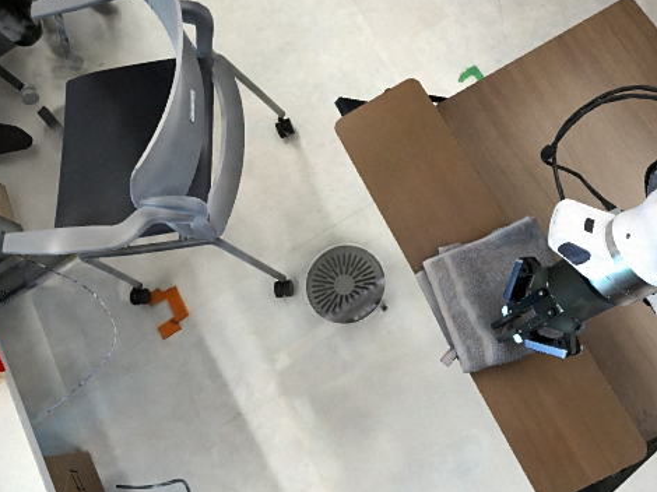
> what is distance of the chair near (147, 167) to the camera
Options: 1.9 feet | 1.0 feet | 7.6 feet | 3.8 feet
3.8 feet
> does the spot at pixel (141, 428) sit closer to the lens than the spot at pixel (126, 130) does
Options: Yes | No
No
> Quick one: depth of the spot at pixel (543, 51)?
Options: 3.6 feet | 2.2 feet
3.6 feet
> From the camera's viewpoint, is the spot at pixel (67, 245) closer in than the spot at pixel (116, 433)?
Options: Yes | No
Yes
